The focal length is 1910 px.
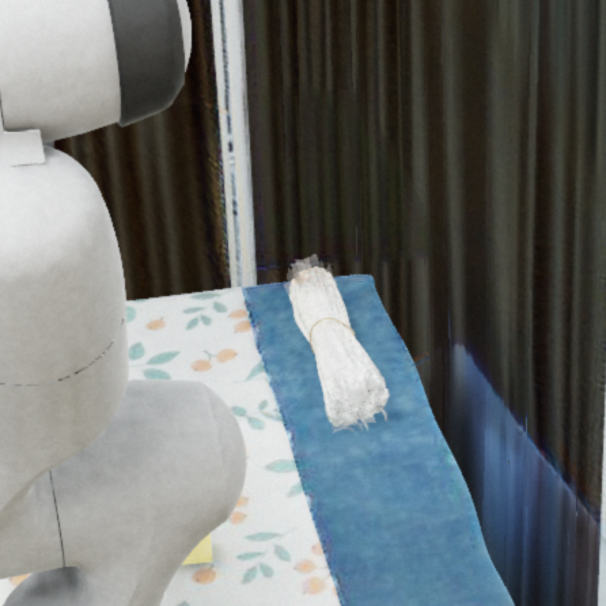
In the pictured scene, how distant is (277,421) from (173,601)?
27.5 cm

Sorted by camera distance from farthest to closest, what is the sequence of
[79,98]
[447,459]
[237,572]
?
[447,459]
[237,572]
[79,98]

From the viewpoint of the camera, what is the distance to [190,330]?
6.620ft

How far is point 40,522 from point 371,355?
826 millimetres

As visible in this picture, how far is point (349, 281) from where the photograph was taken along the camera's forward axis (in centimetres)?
208.9

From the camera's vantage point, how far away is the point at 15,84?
0.971 meters

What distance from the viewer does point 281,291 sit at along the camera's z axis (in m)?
2.079

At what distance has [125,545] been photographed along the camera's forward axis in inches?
47.14

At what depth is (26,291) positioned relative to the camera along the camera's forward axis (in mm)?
981

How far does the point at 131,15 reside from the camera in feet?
3.214

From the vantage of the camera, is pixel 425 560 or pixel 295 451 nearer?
pixel 425 560

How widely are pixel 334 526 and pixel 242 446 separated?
0.510 meters

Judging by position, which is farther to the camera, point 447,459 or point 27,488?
point 447,459

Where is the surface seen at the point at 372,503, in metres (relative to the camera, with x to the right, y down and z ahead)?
(0.063, 0.182, 1.746)

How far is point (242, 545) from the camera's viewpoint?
5.581 feet

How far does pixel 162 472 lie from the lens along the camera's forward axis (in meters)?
1.184

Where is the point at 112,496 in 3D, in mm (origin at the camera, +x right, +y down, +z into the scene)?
(-118, 120, 1179)

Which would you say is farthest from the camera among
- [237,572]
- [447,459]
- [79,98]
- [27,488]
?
[447,459]

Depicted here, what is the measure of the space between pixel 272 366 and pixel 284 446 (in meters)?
0.146

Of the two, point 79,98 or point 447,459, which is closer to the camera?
point 79,98

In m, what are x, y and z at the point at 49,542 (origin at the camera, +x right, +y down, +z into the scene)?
(-0.157, 0.148, 1.181)

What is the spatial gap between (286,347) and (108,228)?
0.979m

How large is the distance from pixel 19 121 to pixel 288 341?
40.21 inches
